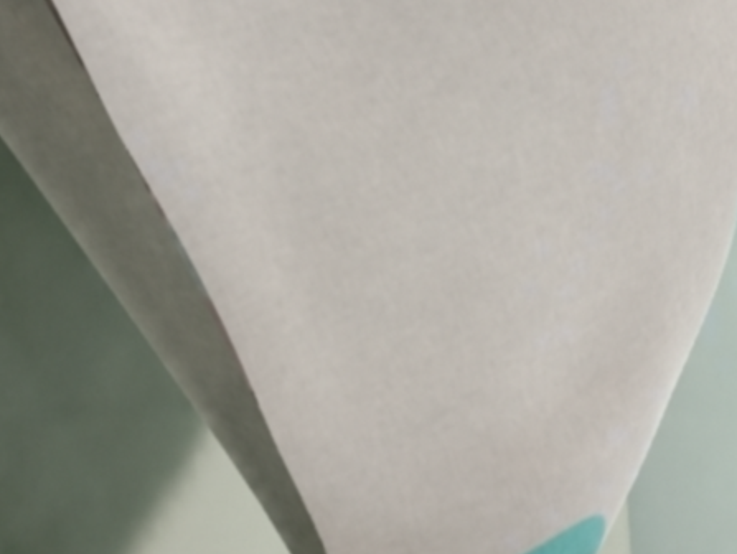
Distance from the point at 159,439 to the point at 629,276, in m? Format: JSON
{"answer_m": 0.160}
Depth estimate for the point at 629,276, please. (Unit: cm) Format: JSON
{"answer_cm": 15.8}
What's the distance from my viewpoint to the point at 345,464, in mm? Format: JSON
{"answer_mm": 138}
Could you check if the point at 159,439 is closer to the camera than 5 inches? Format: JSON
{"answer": false}
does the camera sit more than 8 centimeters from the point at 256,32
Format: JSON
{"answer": true}
